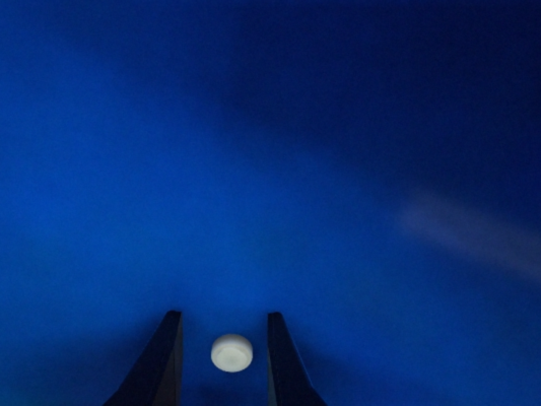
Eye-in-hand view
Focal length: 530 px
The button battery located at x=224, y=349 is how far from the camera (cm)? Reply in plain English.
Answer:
In camera coordinates, the button battery located at x=224, y=349 has a depth of 11.7 centimetres.
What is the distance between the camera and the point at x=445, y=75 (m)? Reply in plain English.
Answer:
The point at x=445, y=75 lies at roughly 0.091 metres from the camera.
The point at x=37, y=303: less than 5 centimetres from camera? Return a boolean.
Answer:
false
